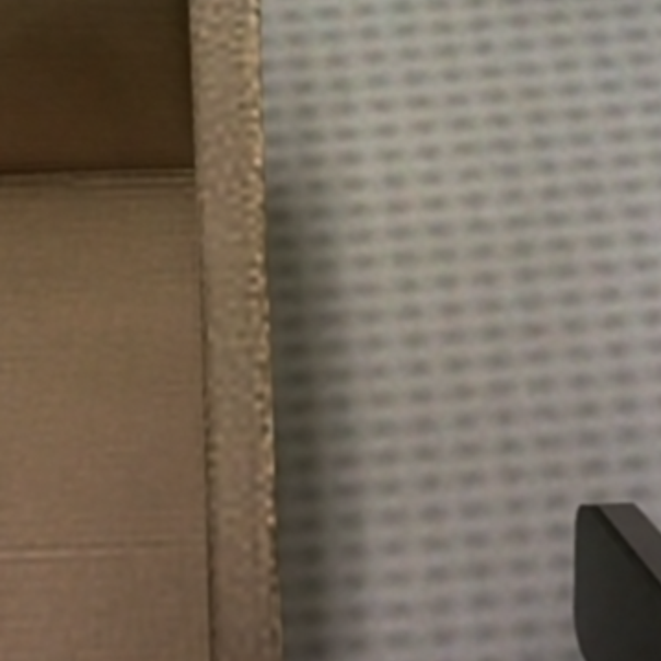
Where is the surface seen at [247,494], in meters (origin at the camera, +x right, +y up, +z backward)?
(-0.013, -0.026, -0.165)

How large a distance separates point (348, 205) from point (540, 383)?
74 mm

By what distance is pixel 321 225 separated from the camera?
0.982 ft

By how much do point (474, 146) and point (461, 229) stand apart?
2.6cm

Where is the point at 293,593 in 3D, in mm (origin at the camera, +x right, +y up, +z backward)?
(-10, -70, -280)

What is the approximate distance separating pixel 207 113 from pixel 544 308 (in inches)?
5.92

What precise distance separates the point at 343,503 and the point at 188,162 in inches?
4.13

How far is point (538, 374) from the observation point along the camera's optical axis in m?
0.296

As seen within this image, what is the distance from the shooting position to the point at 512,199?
0.304m

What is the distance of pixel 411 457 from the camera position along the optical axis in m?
0.289

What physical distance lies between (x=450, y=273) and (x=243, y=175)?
0.440 feet

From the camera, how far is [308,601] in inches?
11.04

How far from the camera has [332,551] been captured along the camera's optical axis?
0.929 feet

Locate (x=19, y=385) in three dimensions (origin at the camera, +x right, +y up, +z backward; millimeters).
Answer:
(-86, -15, -282)

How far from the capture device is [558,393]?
0.968 ft

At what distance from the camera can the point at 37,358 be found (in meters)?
0.284

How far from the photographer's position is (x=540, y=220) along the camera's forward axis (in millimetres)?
304
